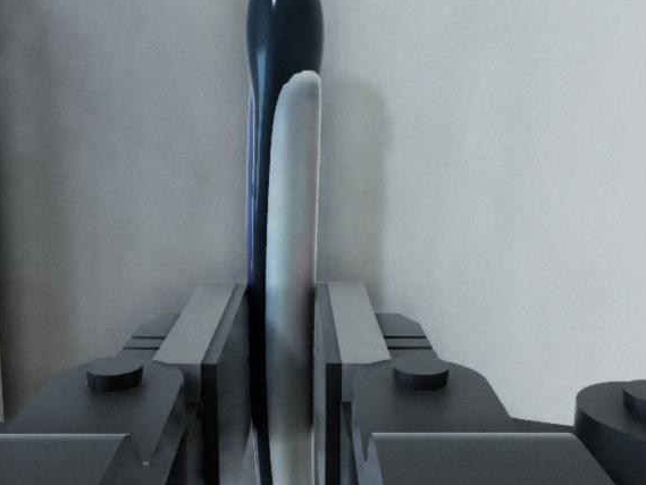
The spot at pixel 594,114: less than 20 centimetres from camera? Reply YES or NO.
YES
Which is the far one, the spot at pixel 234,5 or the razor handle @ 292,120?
the spot at pixel 234,5
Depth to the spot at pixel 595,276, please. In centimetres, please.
12.9 centimetres
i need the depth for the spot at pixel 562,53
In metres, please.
0.122 metres
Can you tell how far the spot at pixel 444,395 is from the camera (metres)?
0.064 metres
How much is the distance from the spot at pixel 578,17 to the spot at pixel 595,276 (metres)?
0.042 metres
